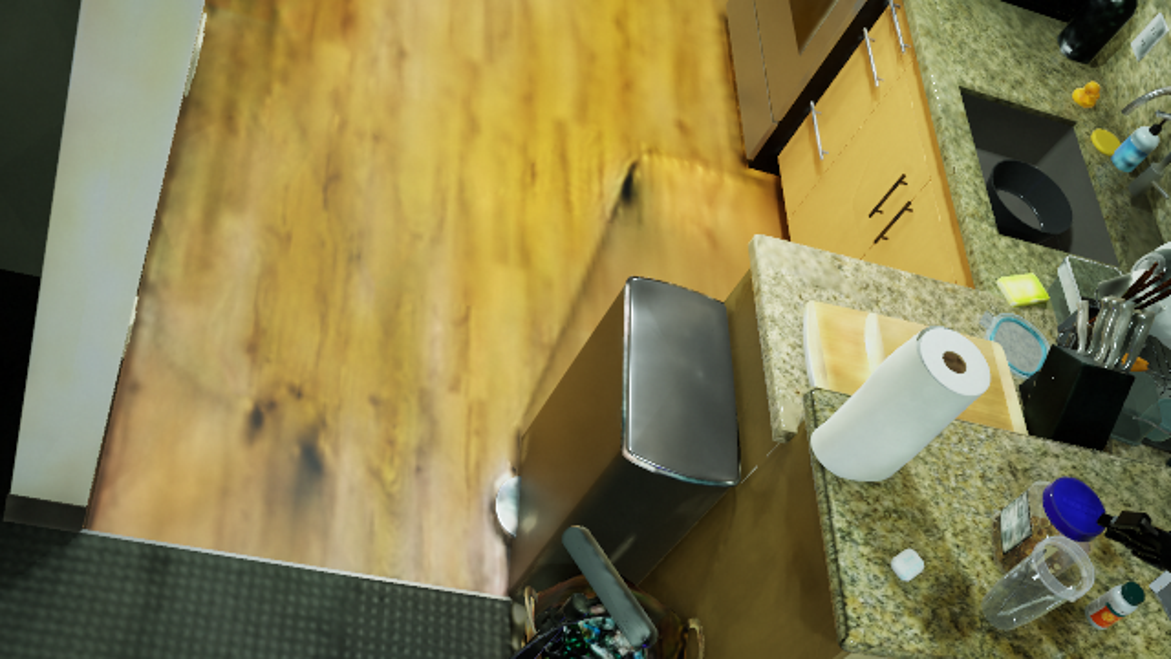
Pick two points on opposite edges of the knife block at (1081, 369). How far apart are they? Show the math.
True size ≈ 17.1 cm
Edges: (1046, 354), (1130, 390)
Size in pixels = √((1130 − 1046)² + (390 − 354)²) = 91 px
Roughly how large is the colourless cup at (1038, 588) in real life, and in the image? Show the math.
True size ≈ 19.8 cm
Edges: (996, 627), (1082, 549)
Size in pixels = √((1082 − 996)² + (627 − 549)²) = 116 px
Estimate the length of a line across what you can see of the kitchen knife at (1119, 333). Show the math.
True size ≈ 13.5 cm
Edges: (1110, 369), (1128, 302)
Size in pixels = √((1128 − 1110)² + (369 − 302)²) = 69 px
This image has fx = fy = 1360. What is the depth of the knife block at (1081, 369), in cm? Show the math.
Distance = focal length × true size ÷ size in pixels = 1360 × 17.1 ÷ 91 = 255.6 cm
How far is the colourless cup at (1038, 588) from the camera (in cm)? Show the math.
Distance = focal length × true size ÷ size in pixels = 1360 × 19.8 ÷ 116 = 232.1 cm
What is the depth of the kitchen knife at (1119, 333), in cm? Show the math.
Distance = focal length × true size ÷ size in pixels = 1360 × 13.5 ÷ 69 = 266.1 cm
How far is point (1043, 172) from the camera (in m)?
3.542
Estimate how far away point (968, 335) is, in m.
2.855
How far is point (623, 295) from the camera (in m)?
2.890
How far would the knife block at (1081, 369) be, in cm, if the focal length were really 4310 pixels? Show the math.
Distance = focal length × true size ÷ size in pixels = 4310 × 17.1 ÷ 91 = 809.9 cm
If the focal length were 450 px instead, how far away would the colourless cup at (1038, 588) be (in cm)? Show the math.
Distance = focal length × true size ÷ size in pixels = 450 × 19.8 ÷ 116 = 76.8 cm
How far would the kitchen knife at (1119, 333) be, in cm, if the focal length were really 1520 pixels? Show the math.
Distance = focal length × true size ÷ size in pixels = 1520 × 13.5 ÷ 69 = 297.4 cm
